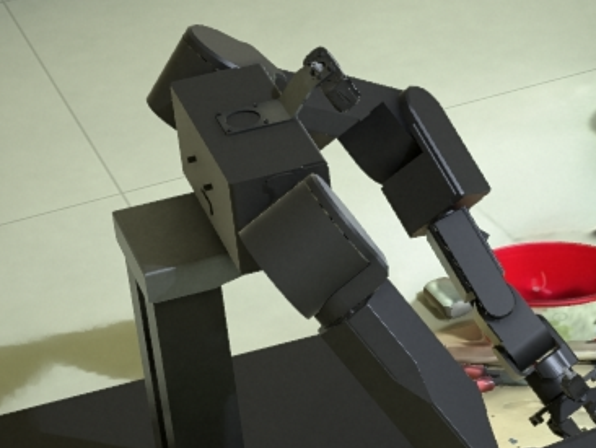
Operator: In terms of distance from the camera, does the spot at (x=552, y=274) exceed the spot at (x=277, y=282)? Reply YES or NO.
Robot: YES
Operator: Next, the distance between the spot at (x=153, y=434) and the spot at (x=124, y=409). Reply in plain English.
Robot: A straight line from the spot at (x=153, y=434) to the spot at (x=124, y=409) would be 0.19 m long.
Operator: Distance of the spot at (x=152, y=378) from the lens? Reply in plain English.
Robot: The distance between the lens and the spot at (x=152, y=378) is 3.26 m.
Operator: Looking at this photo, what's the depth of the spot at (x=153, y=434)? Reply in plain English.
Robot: Measured from the camera, the spot at (x=153, y=434) is 3.36 m away.
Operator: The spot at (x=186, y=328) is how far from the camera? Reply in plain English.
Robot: The range from the camera to the spot at (x=186, y=328) is 3.13 m.
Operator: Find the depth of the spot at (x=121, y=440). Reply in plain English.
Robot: The depth of the spot at (x=121, y=440) is 3.48 m.
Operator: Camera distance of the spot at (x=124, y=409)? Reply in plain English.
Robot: The distance between the lens and the spot at (x=124, y=409) is 3.54 m.
